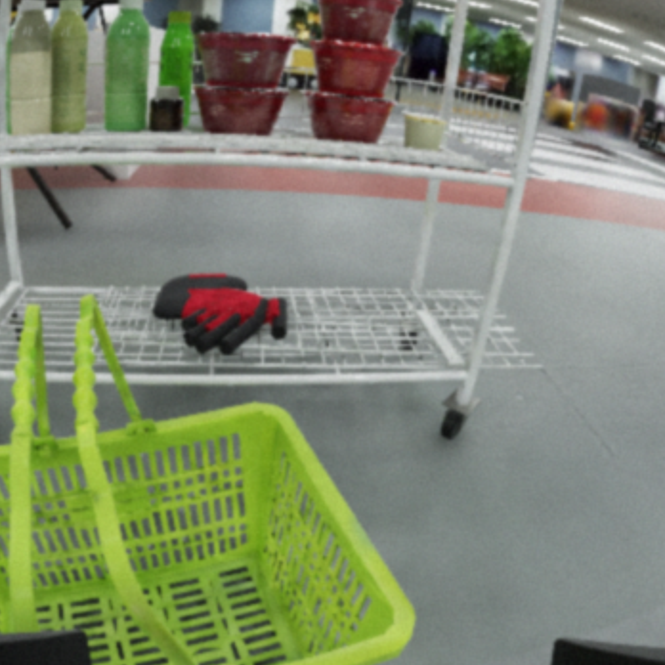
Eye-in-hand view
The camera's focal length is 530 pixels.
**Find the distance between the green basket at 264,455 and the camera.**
That's 480 mm.

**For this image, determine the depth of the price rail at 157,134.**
562 mm or so.

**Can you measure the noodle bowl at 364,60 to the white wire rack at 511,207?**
~247 mm

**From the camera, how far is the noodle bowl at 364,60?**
I'd estimate 561 mm.

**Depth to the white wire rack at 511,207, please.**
Maybe 584 mm.

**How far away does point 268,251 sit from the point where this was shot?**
The depth is 1318 mm.

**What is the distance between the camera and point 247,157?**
Roughly 507 mm.

